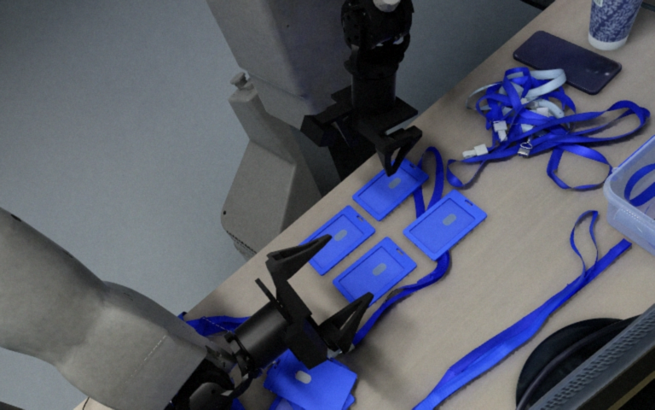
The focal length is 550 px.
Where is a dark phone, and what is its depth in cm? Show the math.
Pixel: (544, 51)
Endpoints: (522, 43), (610, 81)
Size in pixels = √((610 − 522)² + (81 − 43)²) = 96 px
Actual size ≈ 16.3 cm
Distance = focal length × actual size ÷ size in pixels = 550 × 16.3 ÷ 96 = 93.4 cm
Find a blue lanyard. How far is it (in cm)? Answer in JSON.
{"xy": [435, 400], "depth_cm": 68.4}
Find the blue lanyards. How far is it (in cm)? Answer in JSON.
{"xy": [641, 199], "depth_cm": 76.6}
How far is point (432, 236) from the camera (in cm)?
81.2
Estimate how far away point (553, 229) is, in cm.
78.1
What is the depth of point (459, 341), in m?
0.728
